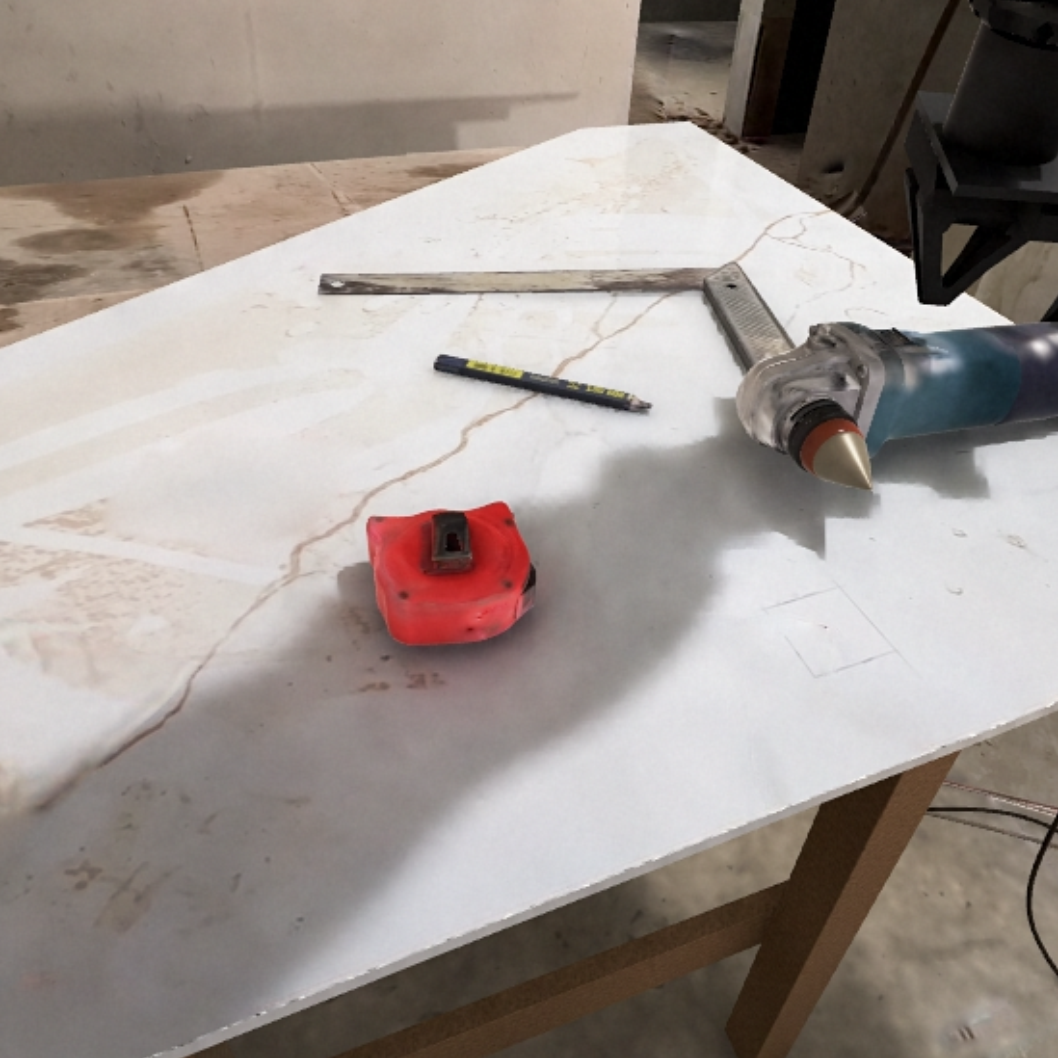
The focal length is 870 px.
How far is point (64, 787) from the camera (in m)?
0.335
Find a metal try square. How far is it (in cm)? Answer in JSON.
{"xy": [754, 324], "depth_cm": 64.5}
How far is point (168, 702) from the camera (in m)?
0.368
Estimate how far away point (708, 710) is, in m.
0.382
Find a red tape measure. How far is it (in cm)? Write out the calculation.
Pixel: (424, 581)
Endpoints: (376, 583), (533, 566)
Apparent span = √((533 − 376)² + (583 − 566)²) = 158 px
Actual span ≈ 7.2 cm
Depth = focal length × actual span / apparent span = 870 × 7.2 / 158 = 39.6 cm
